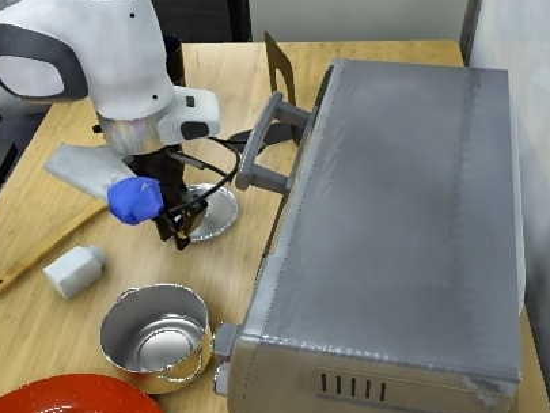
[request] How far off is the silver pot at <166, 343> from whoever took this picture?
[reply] 71.3 cm
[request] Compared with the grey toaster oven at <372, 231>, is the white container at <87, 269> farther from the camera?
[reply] yep
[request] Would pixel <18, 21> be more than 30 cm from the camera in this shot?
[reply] yep
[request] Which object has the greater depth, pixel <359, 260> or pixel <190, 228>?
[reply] pixel <190, 228>
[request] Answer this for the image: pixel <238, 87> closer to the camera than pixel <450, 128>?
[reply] nope
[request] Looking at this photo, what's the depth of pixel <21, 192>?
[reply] 94.6 cm
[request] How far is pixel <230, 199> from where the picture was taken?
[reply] 89.3 cm
